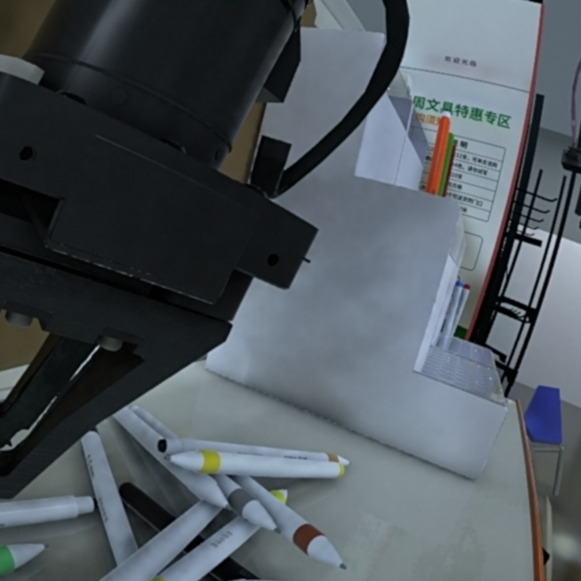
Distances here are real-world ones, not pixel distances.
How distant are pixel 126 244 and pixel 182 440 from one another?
0.150 m

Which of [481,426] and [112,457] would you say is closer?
[112,457]

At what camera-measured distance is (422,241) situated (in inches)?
12.46

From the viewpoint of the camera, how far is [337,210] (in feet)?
1.114

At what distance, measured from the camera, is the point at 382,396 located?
32.9cm

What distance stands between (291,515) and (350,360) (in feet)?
0.596

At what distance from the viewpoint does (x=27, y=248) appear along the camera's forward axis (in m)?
0.070

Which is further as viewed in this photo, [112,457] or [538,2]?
[538,2]

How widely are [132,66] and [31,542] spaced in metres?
0.164

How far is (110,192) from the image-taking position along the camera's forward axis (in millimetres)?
60

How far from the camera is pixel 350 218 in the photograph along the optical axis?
0.336m

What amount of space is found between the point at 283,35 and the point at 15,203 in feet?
0.234

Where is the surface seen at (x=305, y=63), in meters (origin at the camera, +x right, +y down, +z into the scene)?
(0.016, -0.184, 0.345)

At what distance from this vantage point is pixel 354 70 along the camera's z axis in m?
0.330

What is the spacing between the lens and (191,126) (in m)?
0.088

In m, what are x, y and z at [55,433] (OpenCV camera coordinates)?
(-0.059, 0.035, 0.101)

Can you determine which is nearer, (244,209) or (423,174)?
(244,209)
